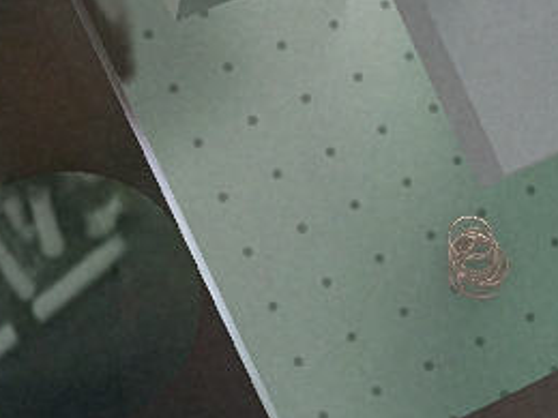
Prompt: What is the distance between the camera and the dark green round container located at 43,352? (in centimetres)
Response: 53.6

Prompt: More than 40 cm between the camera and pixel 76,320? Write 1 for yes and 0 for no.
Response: 1

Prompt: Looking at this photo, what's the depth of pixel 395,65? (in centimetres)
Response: 57.4

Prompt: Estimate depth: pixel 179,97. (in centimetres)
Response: 55.9

